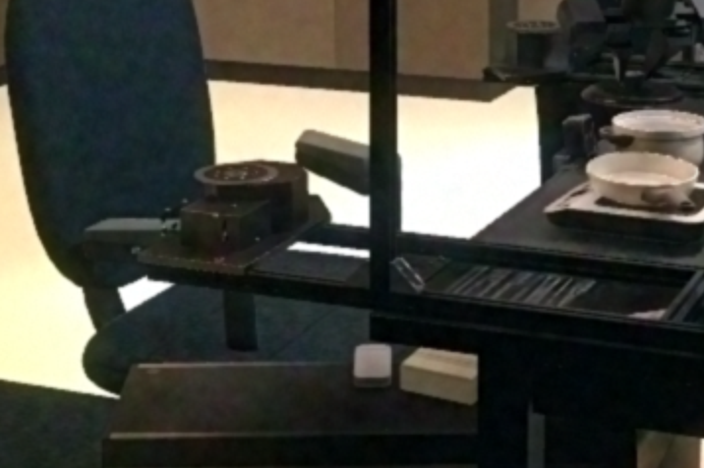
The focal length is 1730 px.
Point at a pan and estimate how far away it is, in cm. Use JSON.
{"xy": [657, 175], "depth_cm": 188.0}
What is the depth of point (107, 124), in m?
2.368
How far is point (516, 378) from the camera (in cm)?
157.1
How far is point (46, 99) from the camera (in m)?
2.251
